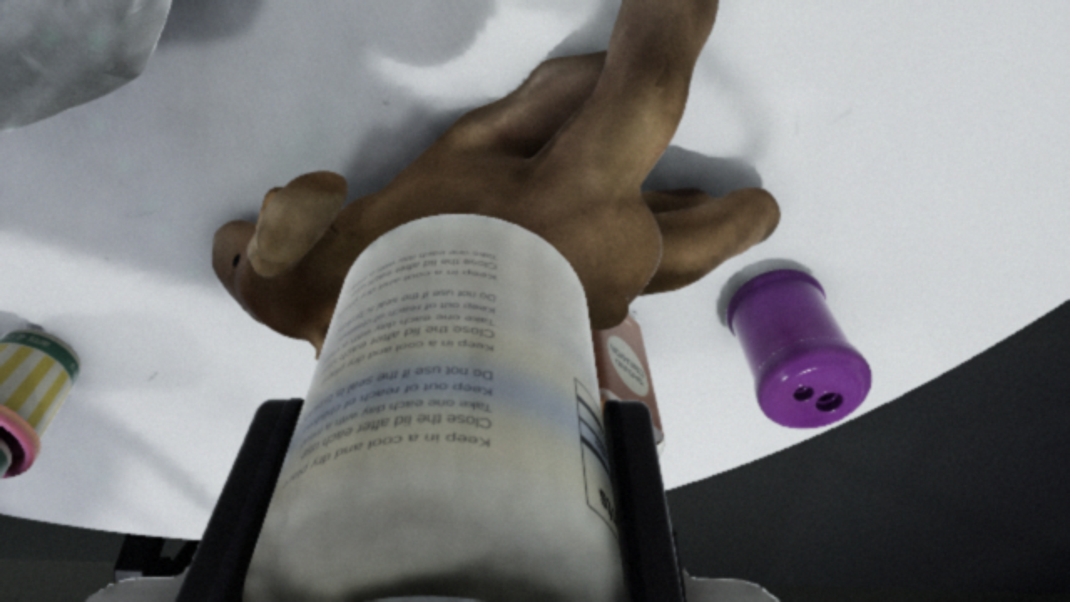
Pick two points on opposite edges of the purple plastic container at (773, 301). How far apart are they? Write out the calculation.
True size ≈ 4.2 cm
Edges: (737, 341), (825, 298)
Size in pixels = √((825 − 737)² + (341 − 298)²) = 98 px
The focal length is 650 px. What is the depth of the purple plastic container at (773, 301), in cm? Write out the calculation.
Depth = focal length × true size / size in pixels = 650 × 4.2 / 98 = 27.9 cm
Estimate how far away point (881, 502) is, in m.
1.59
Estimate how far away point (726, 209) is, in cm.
23.8
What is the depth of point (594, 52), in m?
0.24
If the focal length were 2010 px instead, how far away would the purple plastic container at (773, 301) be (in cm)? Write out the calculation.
Depth = focal length × true size / size in pixels = 2010 × 4.2 / 98 = 86.1 cm
